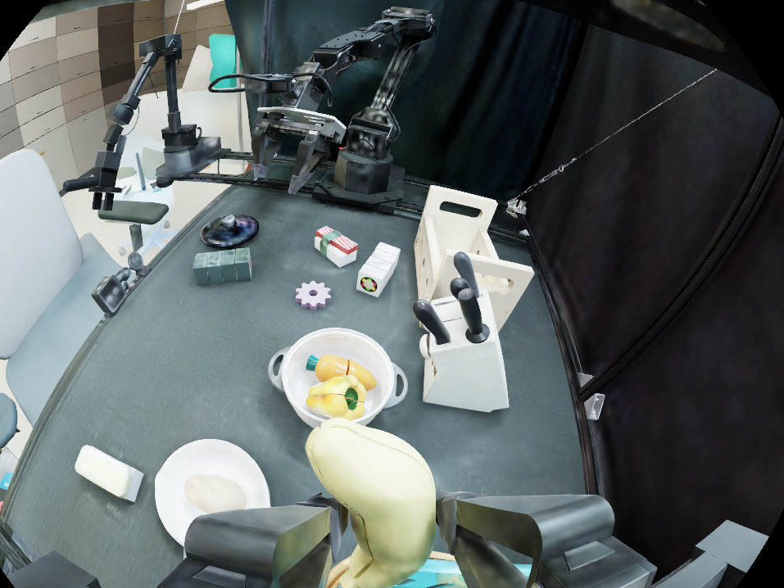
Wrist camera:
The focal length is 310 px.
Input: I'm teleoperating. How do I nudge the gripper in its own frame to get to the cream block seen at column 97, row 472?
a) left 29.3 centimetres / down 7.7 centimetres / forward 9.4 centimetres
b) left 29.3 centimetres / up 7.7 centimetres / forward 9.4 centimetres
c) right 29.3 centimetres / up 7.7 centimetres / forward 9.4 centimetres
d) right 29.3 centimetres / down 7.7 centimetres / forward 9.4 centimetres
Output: a
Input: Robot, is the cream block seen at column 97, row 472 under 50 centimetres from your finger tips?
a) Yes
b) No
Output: a
